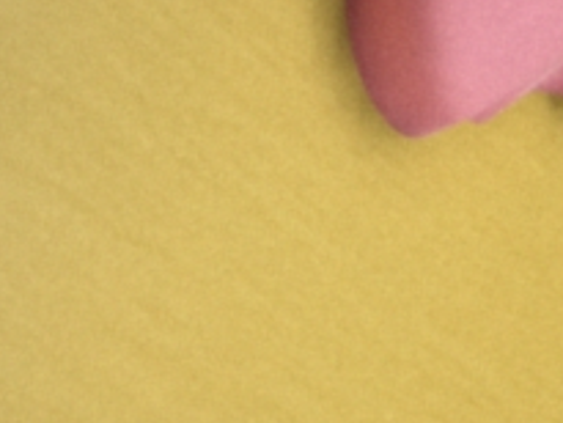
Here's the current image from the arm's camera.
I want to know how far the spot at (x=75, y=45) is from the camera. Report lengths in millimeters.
Around 388 millimeters

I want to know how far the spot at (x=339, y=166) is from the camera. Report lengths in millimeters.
Around 457 millimeters

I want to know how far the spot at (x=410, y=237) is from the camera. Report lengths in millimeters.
Around 484 millimeters

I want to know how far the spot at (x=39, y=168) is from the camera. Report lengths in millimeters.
Around 388 millimeters

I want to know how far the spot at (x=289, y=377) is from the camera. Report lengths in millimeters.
Around 460 millimeters

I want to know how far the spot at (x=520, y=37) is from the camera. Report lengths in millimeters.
Around 424 millimeters

